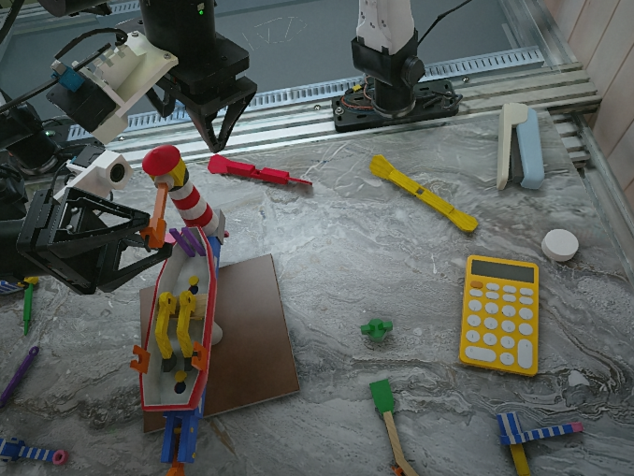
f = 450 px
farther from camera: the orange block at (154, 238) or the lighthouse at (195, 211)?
lighthouse

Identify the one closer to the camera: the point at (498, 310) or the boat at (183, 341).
boat at (183, 341)

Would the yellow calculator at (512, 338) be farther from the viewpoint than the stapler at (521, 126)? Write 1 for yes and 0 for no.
0

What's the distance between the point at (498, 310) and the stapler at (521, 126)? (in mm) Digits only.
286

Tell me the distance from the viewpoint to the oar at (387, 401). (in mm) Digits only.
515

